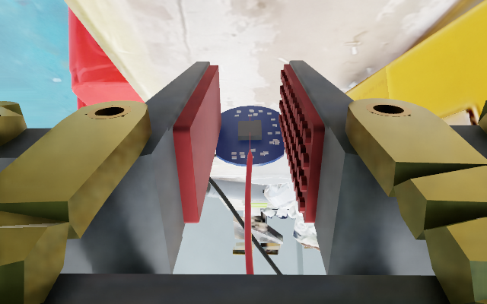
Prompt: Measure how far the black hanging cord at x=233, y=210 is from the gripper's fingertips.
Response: approx. 0.255 m

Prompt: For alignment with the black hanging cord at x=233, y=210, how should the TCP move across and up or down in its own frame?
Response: left by 0.016 m / down by 0.182 m

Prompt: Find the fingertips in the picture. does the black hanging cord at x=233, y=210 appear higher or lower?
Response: lower

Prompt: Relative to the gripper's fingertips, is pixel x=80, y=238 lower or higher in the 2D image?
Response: lower

